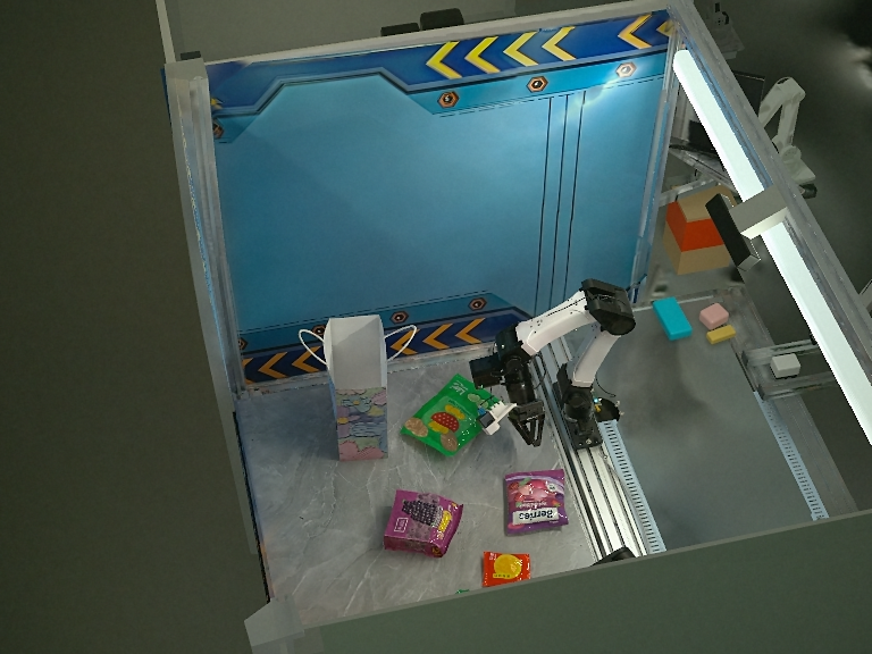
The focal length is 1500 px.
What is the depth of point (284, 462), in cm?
349.2
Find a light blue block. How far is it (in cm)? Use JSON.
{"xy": [664, 309], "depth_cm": 377.2}
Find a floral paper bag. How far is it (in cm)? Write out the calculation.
Position in the image: (360, 372)
Edges: (356, 317), (367, 459)
Size in the image = √((367 - 356)² + (459 - 317)²) = 142 px
Actual size ≈ 33.5 cm
Depth = focal length × actual size / size in the image = 1500 × 33.5 / 142 = 353.9 cm
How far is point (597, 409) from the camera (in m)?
3.59
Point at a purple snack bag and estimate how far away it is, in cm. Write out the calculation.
Position in the image: (408, 520)
Edges: (390, 517), (456, 530)
Size in the image = √((456 - 390)² + (530 - 517)²) = 67 px
Actual size ≈ 14.8 cm
Depth = focal length × actual size / size in the image = 1500 × 14.8 / 67 = 331.3 cm
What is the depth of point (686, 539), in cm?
335.8
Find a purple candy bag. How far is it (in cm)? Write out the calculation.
Position in the image: (542, 501)
Edges: (507, 503), (564, 498)
Size in the image = √((564 - 507)² + (503 - 498)²) = 57 px
Actual size ≈ 12.8 cm
Depth = focal length × actual size / size in the image = 1500 × 12.8 / 57 = 336.8 cm
